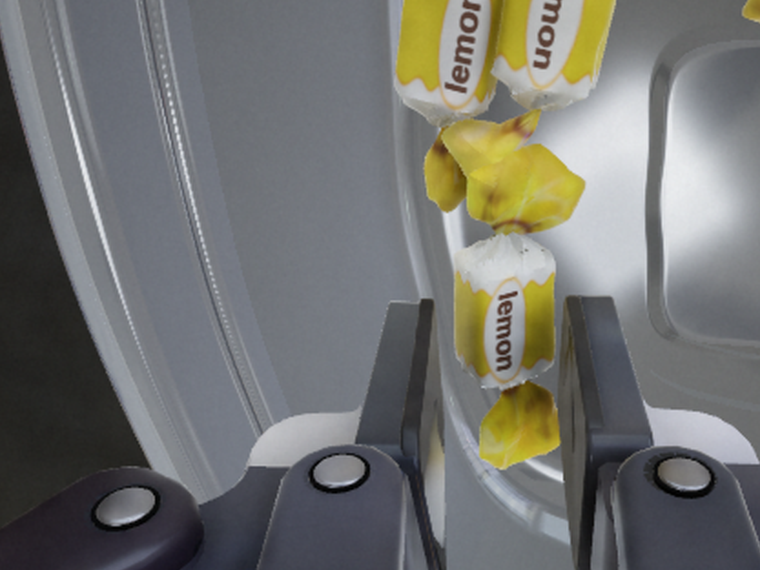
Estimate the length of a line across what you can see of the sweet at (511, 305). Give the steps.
Physical size ≈ 1.6 cm
Opposite edges: (454, 299), (553, 310)
Apparent size = √((553 - 454)² + (310 - 299)²) = 100 px
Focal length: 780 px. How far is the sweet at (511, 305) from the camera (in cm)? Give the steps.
Distance = focal length · physical size / apparent size = 780 · 1.6 / 100 = 12.5 cm
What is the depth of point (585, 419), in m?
0.087
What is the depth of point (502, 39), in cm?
10.2
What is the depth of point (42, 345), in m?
0.177
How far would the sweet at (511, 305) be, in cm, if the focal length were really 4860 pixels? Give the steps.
Distance = focal length · physical size / apparent size = 4860 · 1.6 / 100 = 77.8 cm
